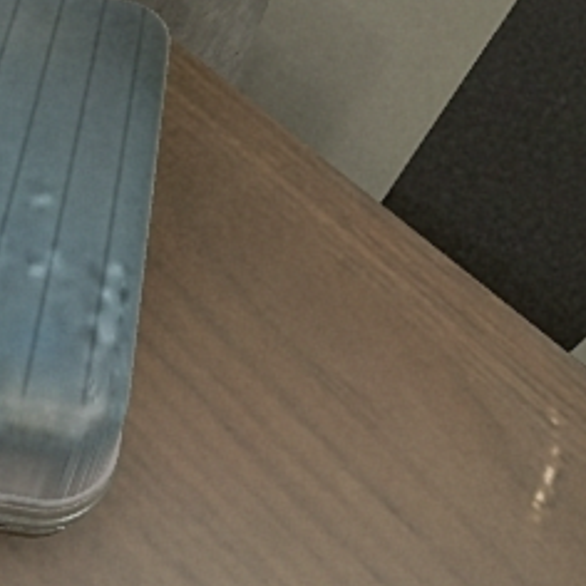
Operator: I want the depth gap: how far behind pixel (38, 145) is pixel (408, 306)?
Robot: about 3.0 inches
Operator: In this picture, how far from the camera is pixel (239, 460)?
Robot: about 7.7 inches
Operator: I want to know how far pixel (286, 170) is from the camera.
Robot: about 9.9 inches
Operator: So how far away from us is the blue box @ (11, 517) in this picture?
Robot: about 6.0 inches
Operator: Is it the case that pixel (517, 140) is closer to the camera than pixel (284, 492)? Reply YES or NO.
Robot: NO
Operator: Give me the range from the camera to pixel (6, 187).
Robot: about 6.1 inches
